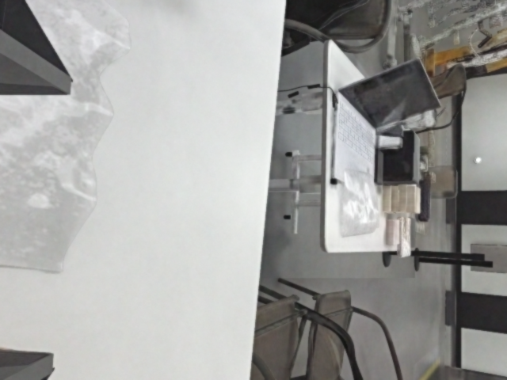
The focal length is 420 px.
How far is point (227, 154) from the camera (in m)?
0.561
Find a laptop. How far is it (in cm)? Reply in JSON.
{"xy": [393, 88], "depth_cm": 122.9}
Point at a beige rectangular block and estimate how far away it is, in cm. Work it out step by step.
Pixel: (394, 207)
Opposite edges: (397, 185), (397, 212)
Size in the image = 212 − 185 = 27 px
Physical size ≈ 10.5 cm
Distance from the camera = focal length × physical size / size in the image = 420 × 10.5 / 27 = 163.3 cm
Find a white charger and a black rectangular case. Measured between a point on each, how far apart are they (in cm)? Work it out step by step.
White charger: at (396, 141), depth ≈ 148.9 cm
Black rectangular case: at (377, 161), depth ≈ 151.5 cm
Offset across the image ≈ 9.0 cm
Depth offset = 151.5 − 148.9 = 2.6 cm
Distance = √(offset across the image² + depth offset²) = √(9.0² + 2.6²) = 9.4 cm
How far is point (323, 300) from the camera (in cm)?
176.9
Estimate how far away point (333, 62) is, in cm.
120.2
